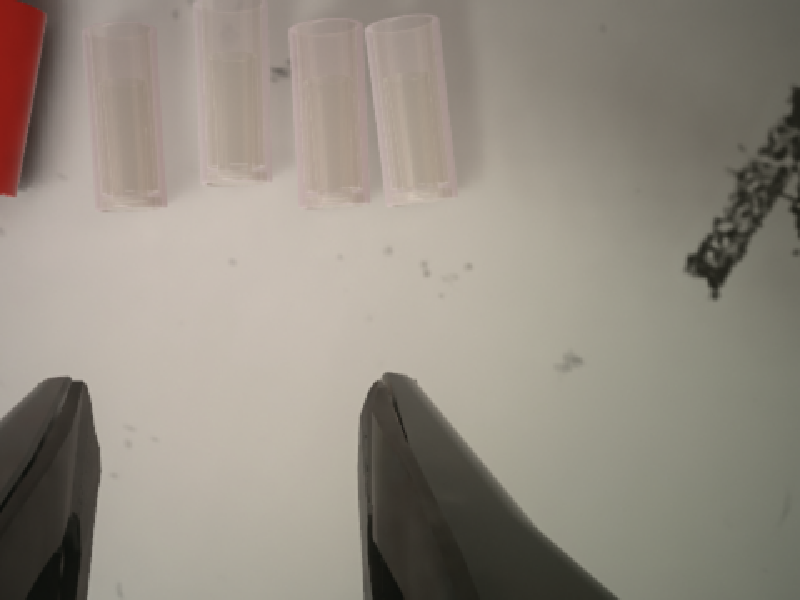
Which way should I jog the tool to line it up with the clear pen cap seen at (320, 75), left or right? Right
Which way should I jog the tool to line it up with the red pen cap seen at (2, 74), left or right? Left
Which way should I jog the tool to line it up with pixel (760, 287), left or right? Right
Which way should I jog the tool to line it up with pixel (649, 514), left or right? Right
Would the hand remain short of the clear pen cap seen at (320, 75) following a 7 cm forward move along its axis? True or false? True
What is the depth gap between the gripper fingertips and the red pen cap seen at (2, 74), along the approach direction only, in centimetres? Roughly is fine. 11 cm
